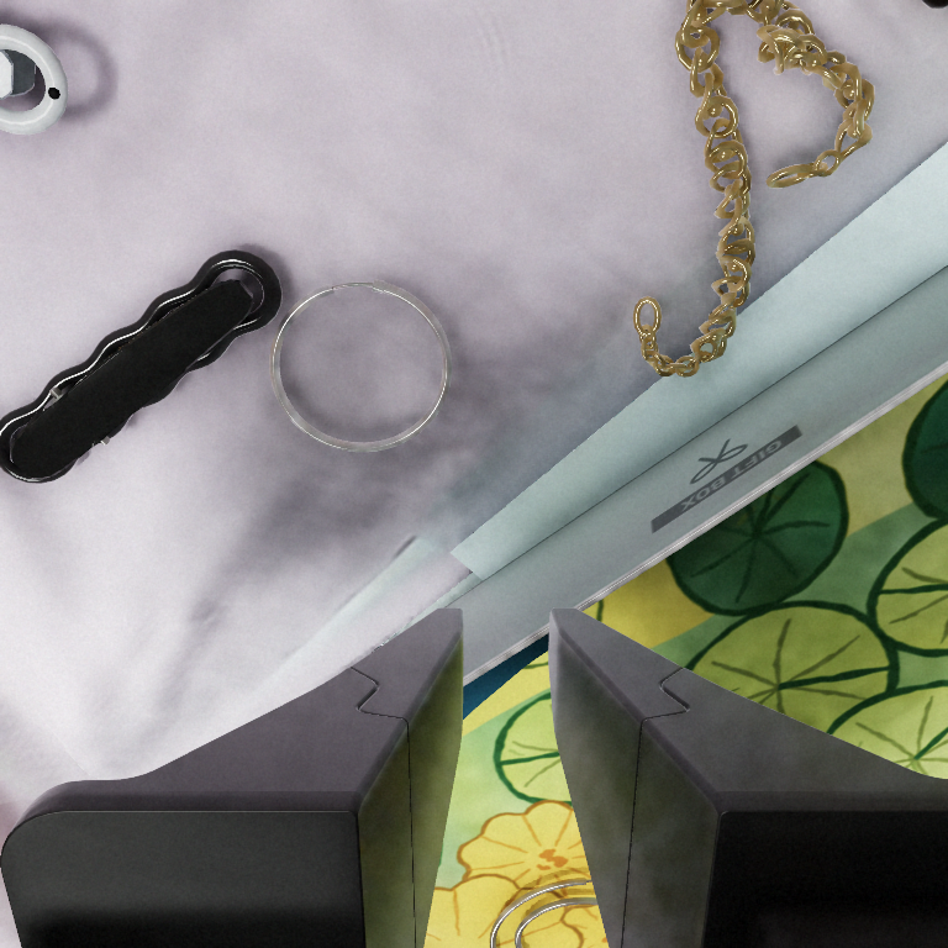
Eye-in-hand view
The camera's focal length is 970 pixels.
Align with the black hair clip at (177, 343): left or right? left
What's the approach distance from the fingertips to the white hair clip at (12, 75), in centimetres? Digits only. 2.6
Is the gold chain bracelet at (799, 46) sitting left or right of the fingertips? right
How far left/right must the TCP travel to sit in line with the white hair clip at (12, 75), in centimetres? left: 7.3
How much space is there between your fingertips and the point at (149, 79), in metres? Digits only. 0.103
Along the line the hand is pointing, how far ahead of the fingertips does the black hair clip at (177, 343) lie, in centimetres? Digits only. 3.5
